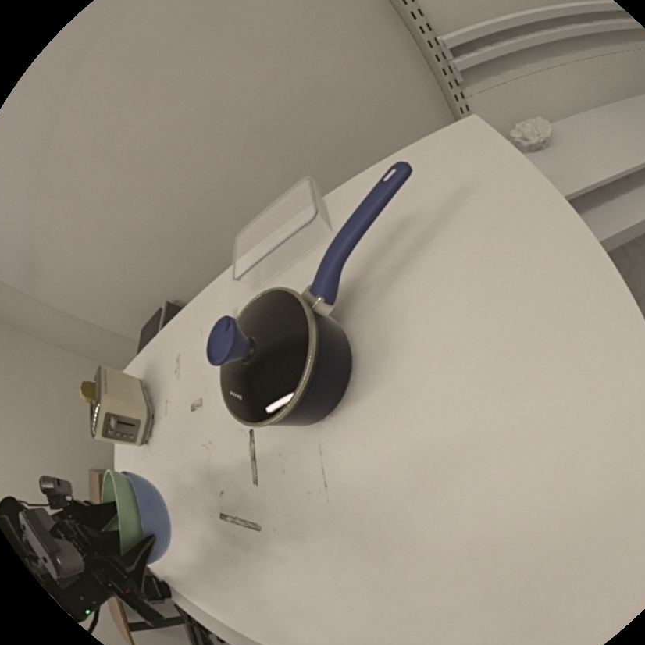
closer to viewer the clear plastic container at <251, 261> vs the glass pot lid at <269, 344> ... the glass pot lid
the dark saucepan at <319, 296> camera depth ... 303 mm
line length the blue bowl at <153, 524> to the glass pot lid at <269, 344> ... 267 mm
nearer to lens (the blue bowl at <153, 524> / the surface at <535, 447>) ... the surface at <535, 447>
camera-to-surface at <188, 575> distance ... 420 mm
